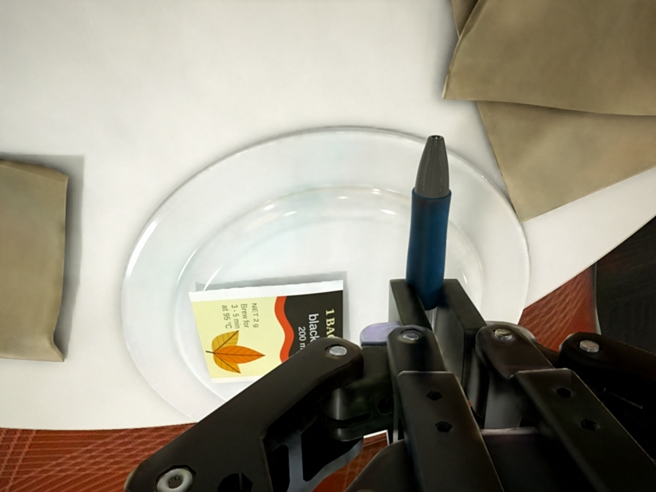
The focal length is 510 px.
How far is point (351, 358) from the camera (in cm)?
11.6
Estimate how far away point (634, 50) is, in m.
0.178
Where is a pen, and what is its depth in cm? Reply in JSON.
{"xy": [430, 214], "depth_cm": 14.5}
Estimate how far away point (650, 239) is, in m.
1.259
